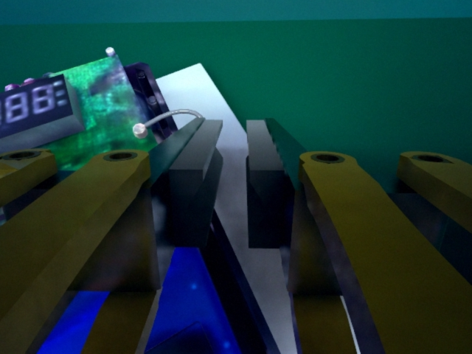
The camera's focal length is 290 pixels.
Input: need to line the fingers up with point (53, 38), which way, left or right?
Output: Left
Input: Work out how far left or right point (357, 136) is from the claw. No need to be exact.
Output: Right 7 cm
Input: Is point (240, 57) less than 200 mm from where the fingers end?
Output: Yes
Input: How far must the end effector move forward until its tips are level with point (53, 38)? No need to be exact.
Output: ~11 cm
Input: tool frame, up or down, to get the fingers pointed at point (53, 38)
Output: Up
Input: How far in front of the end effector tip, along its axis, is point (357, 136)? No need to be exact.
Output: ~5 cm
